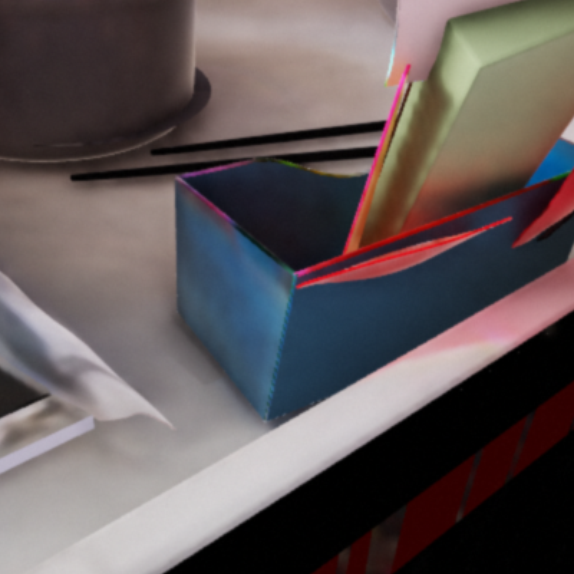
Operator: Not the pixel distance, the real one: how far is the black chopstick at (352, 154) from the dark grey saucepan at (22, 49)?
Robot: 163 mm
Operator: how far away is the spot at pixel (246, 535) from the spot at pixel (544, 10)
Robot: 144 mm
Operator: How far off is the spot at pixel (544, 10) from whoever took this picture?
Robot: 198 mm
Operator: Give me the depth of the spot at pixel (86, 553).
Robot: 166 mm
